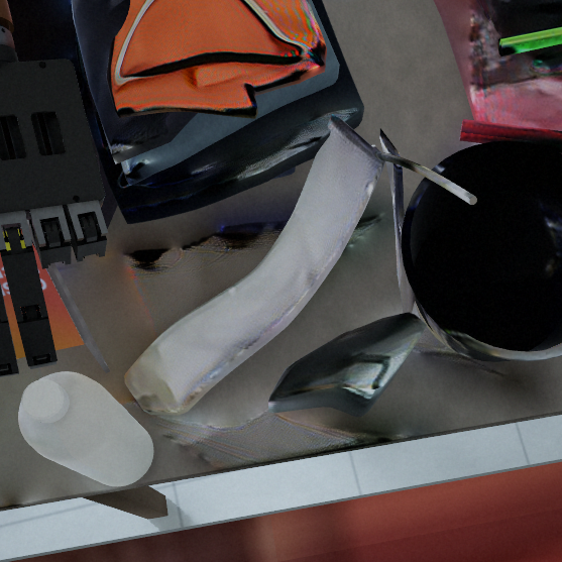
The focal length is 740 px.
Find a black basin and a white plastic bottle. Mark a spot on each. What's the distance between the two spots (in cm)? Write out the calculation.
Black basin: at (492, 293), depth: about 91.2 cm
White plastic bottle: at (92, 432), depth: about 59.5 cm
Gap in the image plane: about 41.5 cm
Depth gap = 91.2 - 59.5 = 31.7 cm
Total distance = sqrt(gap in the image plane^2 + depth gap^2) = sqrt(41.5^2 + 31.7^2) = 52.2 cm
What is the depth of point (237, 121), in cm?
79.6
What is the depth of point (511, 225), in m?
0.94
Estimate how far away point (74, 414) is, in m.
0.58
